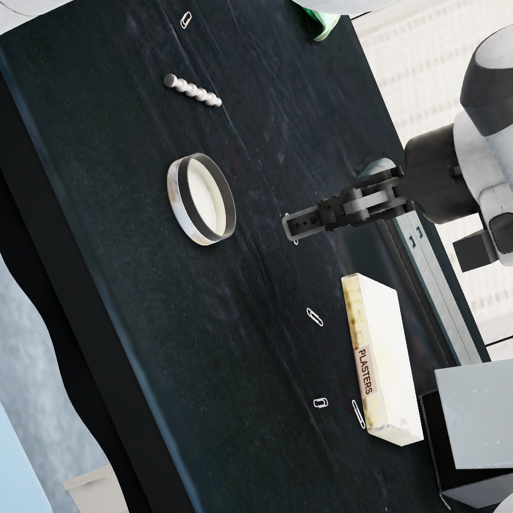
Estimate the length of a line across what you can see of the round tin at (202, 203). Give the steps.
True span ≈ 7.3 cm
Edges: (185, 156), (217, 241)
Span in the image = √((217 − 185)² + (241 − 156)²) = 91 px
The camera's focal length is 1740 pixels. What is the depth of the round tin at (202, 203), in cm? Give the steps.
Depth = focal length × true span / span in the image = 1740 × 7.3 / 91 = 139.6 cm
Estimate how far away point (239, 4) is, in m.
1.631
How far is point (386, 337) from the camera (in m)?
1.623
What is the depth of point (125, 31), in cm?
141.0
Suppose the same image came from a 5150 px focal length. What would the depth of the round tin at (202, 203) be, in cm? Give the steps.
Depth = focal length × true span / span in the image = 5150 × 7.3 / 91 = 413.1 cm
